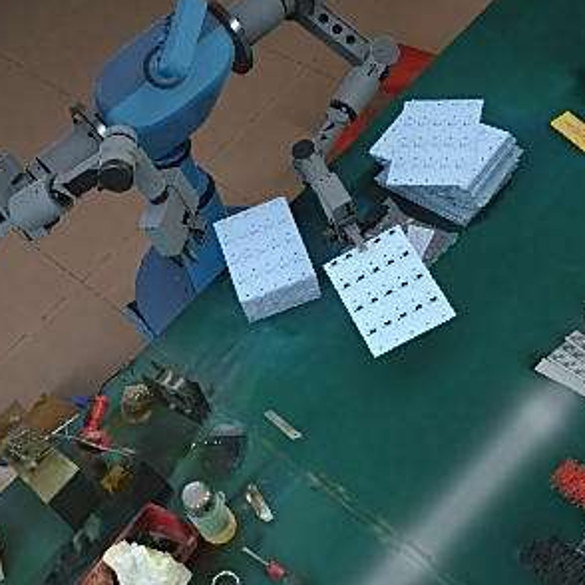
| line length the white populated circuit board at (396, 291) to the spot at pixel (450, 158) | 0.4 m |
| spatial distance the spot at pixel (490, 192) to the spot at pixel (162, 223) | 0.7 m |
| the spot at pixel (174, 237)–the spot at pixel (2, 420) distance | 1.1 m |
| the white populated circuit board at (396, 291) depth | 1.7 m |
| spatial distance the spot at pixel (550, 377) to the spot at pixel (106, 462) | 0.9 m |
